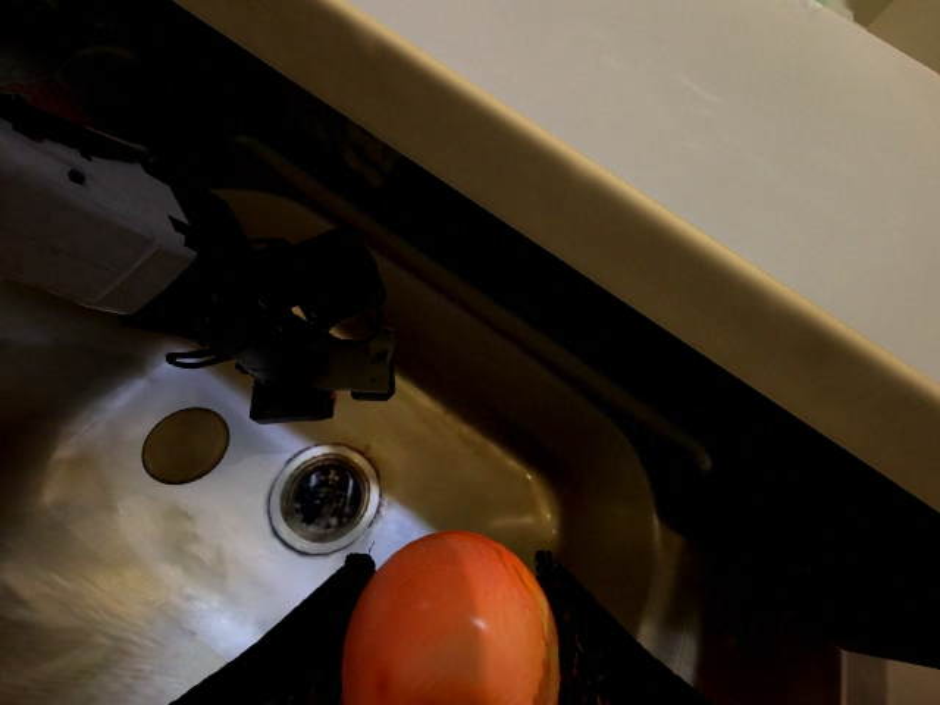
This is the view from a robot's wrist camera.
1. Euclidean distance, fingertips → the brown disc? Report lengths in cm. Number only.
41.3
